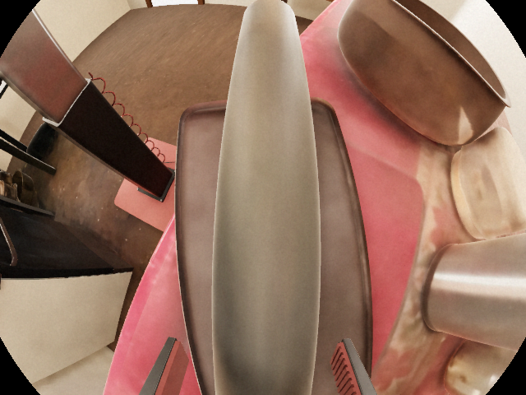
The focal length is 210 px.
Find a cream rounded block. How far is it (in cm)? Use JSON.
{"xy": [492, 165], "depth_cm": 15.4}
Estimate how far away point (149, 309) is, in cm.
18.7
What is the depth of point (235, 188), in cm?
12.7
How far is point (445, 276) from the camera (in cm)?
17.1
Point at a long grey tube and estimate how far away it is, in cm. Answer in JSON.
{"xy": [260, 294], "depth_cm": 10.5}
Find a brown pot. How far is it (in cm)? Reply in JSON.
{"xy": [460, 108], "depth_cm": 16.3}
